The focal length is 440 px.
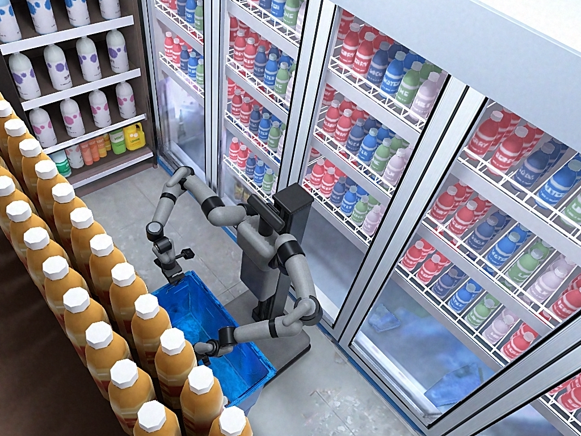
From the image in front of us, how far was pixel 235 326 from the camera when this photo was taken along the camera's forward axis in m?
1.822

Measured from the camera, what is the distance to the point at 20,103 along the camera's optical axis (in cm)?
107.1

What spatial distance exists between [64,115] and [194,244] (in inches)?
43.52

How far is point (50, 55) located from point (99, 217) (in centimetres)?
108.1

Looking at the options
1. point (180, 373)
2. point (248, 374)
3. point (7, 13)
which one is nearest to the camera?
point (180, 373)

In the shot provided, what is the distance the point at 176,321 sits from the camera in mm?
2107

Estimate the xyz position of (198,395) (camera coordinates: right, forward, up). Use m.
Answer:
(-0.123, 0.588, -0.236)

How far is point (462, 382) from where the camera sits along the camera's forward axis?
93.48 inches

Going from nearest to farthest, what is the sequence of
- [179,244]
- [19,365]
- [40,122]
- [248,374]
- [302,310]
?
[19,365] < [302,310] < [248,374] < [40,122] < [179,244]

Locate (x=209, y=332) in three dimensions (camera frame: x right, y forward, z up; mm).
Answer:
(-380, 2063, -536)

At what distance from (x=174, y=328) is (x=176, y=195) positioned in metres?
1.245

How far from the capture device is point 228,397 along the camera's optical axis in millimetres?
1933

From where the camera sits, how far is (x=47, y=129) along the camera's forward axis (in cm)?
258.4

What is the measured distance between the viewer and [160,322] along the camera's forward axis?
65.6cm

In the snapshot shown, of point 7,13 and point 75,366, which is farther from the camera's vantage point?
point 7,13

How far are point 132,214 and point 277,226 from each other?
1.814m

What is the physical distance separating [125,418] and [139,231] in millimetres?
2482

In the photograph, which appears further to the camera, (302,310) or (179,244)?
(179,244)

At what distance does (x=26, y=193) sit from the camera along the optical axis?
3.087ft

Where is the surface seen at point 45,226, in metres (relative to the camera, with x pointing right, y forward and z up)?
(-0.422, 0.760, -0.014)

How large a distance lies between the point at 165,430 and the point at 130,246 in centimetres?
248.7

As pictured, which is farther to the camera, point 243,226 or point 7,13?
point 7,13

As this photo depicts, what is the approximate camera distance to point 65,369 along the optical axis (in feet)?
2.515
